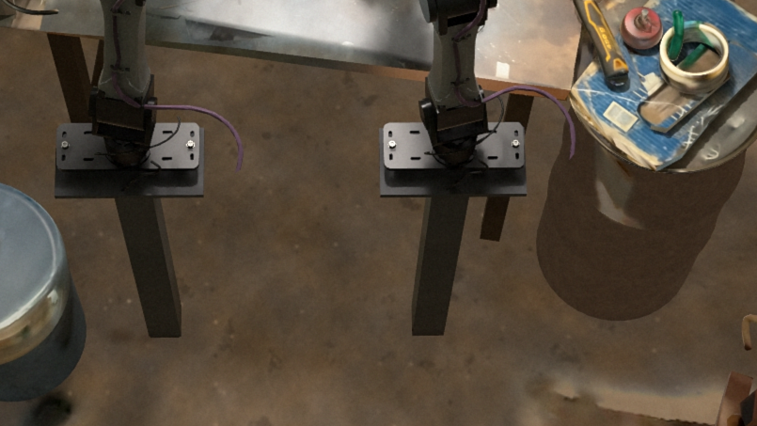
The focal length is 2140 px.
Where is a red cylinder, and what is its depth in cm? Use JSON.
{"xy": [647, 31], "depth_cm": 313.7}
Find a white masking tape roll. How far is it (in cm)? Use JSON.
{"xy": [667, 69], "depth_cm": 310.3}
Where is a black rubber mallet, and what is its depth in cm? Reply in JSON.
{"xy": [610, 46], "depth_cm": 312.6}
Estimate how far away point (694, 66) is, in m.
3.14
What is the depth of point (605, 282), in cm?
363.0
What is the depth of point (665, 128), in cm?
309.9
